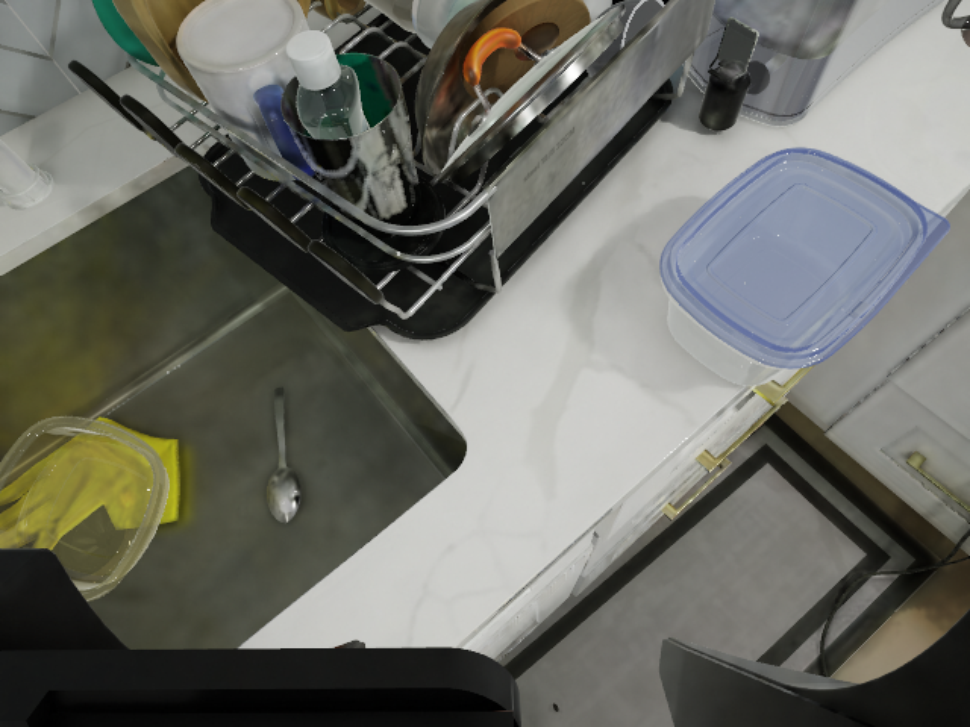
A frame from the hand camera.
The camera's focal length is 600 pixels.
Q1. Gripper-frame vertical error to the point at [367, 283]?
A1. Up by 0.034 metres.

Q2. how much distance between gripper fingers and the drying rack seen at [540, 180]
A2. Roughly 0.298 metres.

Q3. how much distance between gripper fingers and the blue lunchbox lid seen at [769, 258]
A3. Roughly 0.312 metres.

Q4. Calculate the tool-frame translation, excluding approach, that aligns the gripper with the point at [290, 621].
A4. Left by 0.128 metres and down by 0.165 metres.

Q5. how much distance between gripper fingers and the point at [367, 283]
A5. Roughly 0.224 metres.

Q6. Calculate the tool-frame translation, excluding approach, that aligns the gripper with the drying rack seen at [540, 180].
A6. Right by 0.024 metres and up by 0.079 metres.

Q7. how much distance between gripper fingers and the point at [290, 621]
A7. Roughly 0.263 metres.

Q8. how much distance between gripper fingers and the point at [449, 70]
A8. Roughly 0.378 metres.

